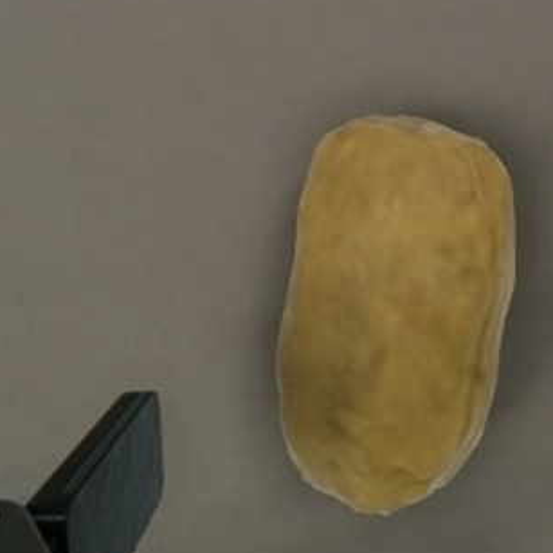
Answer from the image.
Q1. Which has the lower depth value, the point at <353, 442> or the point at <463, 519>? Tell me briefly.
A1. I'd say the point at <353, 442>.

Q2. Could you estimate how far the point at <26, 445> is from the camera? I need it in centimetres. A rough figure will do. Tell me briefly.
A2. It's about 19 cm away.

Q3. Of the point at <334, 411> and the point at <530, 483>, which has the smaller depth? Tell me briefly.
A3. Pretty sure it's the point at <334, 411>.

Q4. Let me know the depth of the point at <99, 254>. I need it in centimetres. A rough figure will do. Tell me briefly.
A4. Roughly 17 cm.

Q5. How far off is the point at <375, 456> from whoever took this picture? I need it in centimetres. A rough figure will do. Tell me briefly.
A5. Close to 13 cm.

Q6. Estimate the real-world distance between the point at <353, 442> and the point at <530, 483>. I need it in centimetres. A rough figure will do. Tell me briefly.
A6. Estimated: 8 cm.

